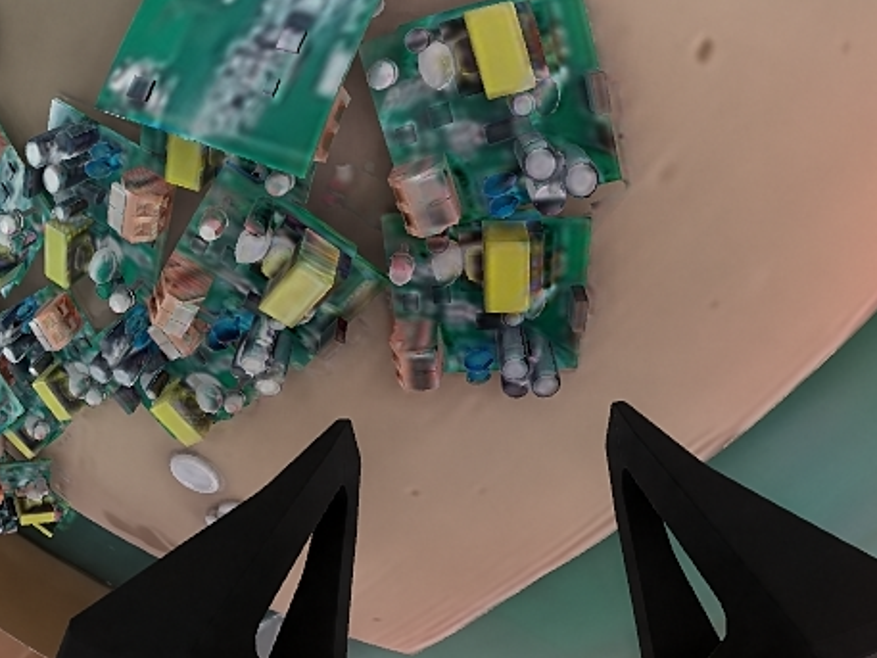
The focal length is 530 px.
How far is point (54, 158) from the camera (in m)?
0.088
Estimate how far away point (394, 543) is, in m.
0.189
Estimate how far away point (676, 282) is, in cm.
13.4
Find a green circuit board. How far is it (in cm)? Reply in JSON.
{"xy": [453, 321], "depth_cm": 13.2}
